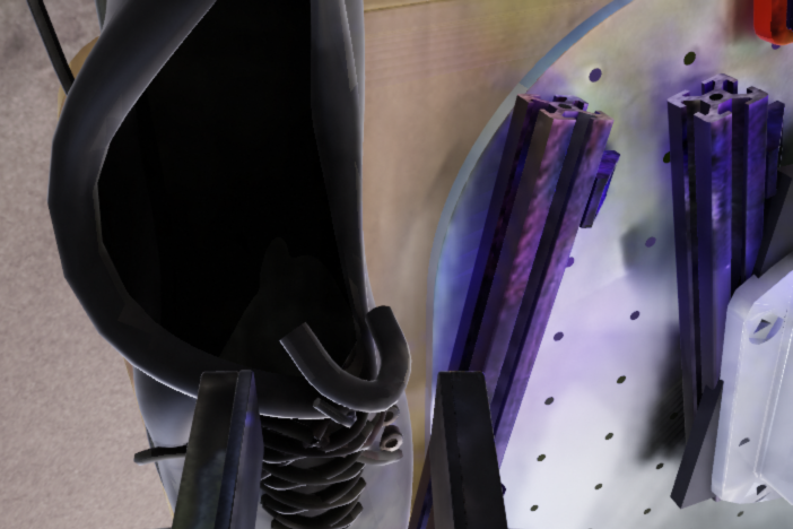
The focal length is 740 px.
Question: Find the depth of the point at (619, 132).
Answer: 28.2cm.

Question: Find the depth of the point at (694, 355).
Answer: 36.0cm.

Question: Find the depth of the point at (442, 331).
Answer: 30.8cm.

